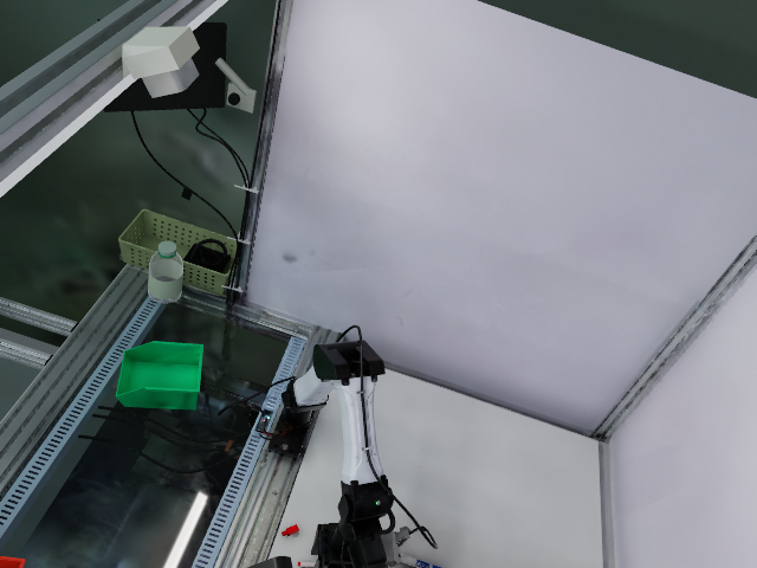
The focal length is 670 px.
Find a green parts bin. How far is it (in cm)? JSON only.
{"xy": [167, 370], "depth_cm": 157.1}
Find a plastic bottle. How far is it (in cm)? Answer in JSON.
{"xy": [160, 284], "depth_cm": 166.3}
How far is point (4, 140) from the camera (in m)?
0.519
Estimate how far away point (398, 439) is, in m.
1.602
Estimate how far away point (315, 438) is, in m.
1.548
